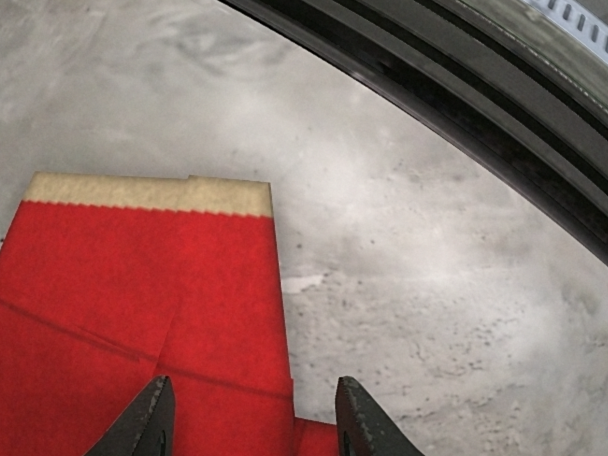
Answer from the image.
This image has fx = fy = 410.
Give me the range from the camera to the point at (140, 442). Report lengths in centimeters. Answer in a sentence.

The depth of the point at (140, 442) is 6.8 cm.

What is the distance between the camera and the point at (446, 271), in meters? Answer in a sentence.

In camera coordinates, the point at (446, 271) has a depth of 0.146 m.

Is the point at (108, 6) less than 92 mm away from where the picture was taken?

no

